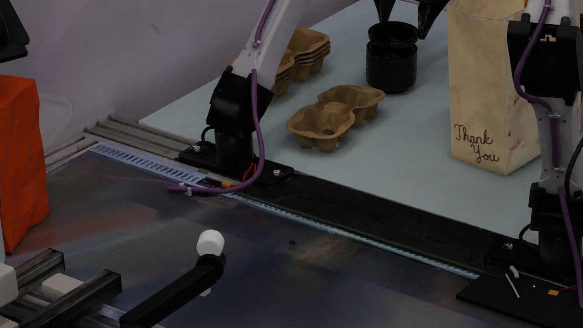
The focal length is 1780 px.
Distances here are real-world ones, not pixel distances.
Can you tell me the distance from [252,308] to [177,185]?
0.408 meters

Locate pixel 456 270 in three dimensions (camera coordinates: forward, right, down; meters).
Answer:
(2.608, 0.241, 0.156)

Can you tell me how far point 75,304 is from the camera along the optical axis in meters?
2.508

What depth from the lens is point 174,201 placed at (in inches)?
112.29

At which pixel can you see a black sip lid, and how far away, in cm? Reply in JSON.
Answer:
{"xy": [409, 62], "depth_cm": 314.1}

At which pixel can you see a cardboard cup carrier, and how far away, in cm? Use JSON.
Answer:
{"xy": [351, 103], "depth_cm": 311.4}

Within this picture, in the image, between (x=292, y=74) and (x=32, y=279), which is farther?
(x=292, y=74)

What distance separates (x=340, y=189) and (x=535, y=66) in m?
0.588

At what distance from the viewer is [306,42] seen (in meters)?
3.267

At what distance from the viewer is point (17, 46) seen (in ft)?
8.579

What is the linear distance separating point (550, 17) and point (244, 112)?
2.334 feet

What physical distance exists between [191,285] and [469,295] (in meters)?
0.463

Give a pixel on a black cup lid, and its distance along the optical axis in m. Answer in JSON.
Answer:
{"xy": [403, 36], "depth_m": 3.177}

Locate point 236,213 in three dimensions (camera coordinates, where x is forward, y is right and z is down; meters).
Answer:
(2.804, -0.087, 0.078)

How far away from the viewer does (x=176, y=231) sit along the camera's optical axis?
2.765 metres

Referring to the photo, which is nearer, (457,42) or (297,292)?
(297,292)

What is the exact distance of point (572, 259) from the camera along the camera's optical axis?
255.3 cm

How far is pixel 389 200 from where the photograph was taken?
9.257ft

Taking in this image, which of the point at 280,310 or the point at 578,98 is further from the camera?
the point at 578,98

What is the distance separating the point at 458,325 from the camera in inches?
97.88
